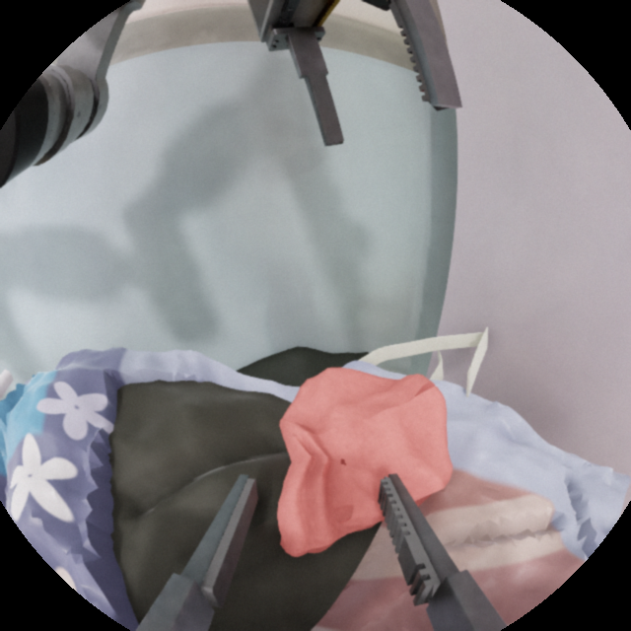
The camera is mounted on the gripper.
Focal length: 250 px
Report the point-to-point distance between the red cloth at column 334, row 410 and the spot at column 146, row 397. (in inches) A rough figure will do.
5 inches or so.

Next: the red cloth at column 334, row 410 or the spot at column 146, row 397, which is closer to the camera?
It looks like the red cloth at column 334, row 410 is nearer.

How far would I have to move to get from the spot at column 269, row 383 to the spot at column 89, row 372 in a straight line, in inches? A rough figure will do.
It comes to 6 inches.

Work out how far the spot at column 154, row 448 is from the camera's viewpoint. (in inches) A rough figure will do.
It's 4 inches away.

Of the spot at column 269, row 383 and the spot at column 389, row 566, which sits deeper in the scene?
That's the spot at column 269, row 383.

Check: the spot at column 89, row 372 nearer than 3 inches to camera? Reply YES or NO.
NO

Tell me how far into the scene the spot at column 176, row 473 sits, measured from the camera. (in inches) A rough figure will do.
Estimated at 4 inches.

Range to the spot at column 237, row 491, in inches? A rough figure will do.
That's 3 inches.

